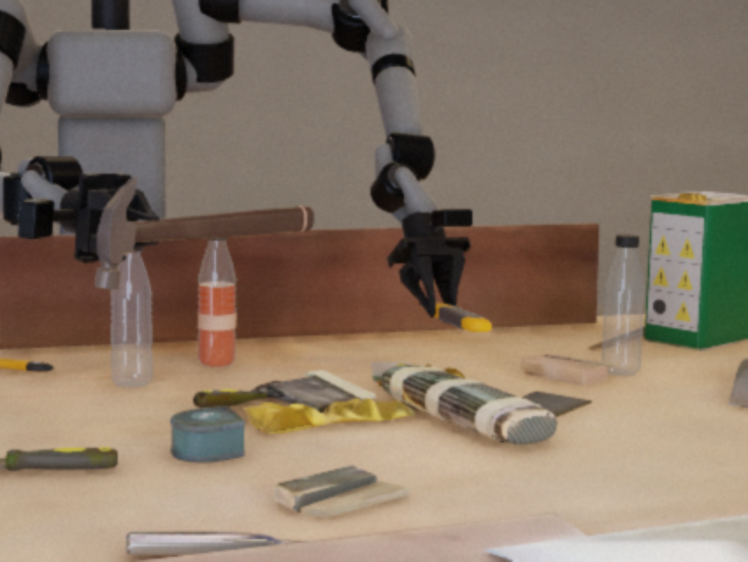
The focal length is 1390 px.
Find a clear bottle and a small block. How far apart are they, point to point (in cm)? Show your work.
Clear bottle: at (127, 304), depth ≈ 185.0 cm
Small block: at (573, 366), depth ≈ 194.4 cm
Offset across the image ≈ 62.0 cm
Depth offset = 194.4 − 185.0 = 9.4 cm
Total distance = √(offset across the image² + depth offset²) = √(62.0² + 9.4²) = 62.7 cm
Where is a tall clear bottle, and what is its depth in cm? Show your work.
Pixel: (620, 327)
Opposite edges: (620, 375), (627, 247)
Size in the image = √((627 − 620)² + (375 − 247)²) = 128 px
Real size ≈ 18.2 cm
Distance from the camera = focal length × real size ÷ size in the image = 1390 × 18.2 ÷ 128 = 197.6 cm
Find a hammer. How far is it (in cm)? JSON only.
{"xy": [113, 250], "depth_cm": 149.6}
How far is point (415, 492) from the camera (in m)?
1.440
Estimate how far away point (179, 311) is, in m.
2.173
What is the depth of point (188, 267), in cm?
216.8
